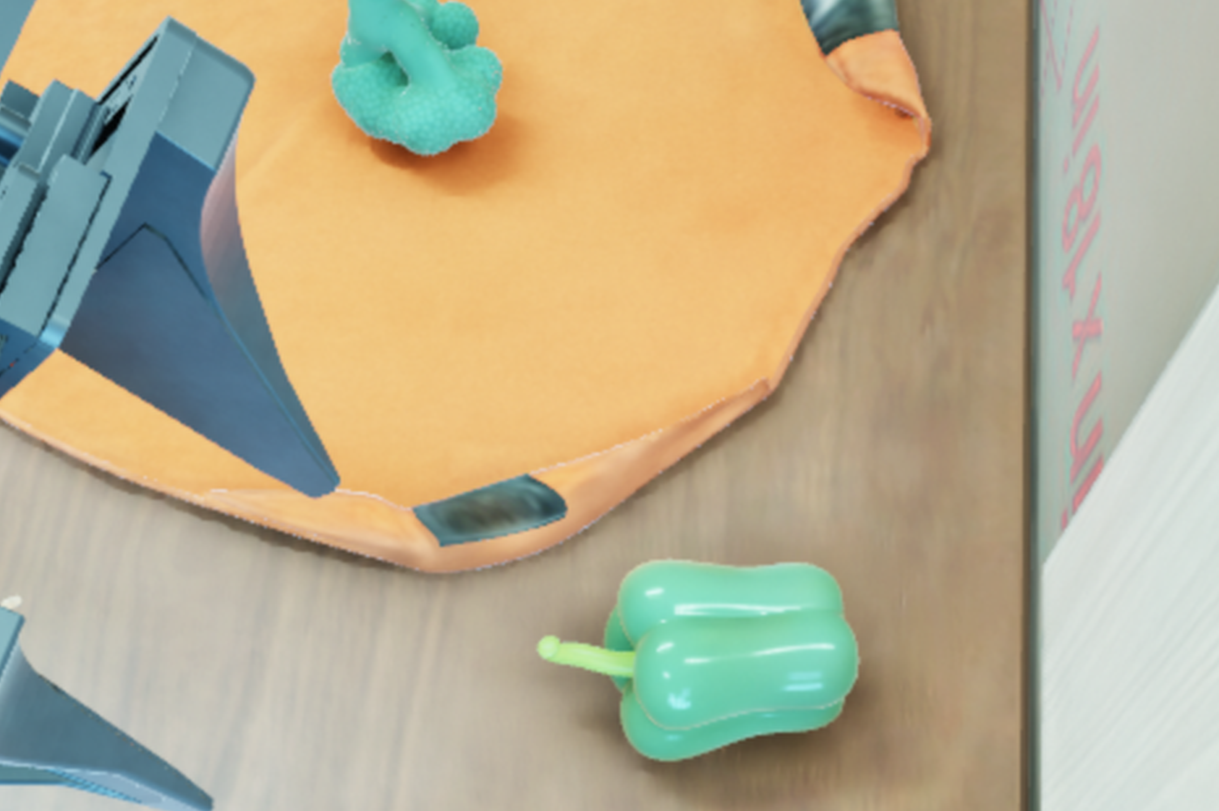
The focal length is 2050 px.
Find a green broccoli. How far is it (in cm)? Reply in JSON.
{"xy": [398, 37], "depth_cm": 59.8}
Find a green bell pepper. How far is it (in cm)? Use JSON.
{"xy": [689, 637], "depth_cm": 48.6}
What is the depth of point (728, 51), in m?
0.637
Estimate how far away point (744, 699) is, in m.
0.491
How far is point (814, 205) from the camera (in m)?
0.603
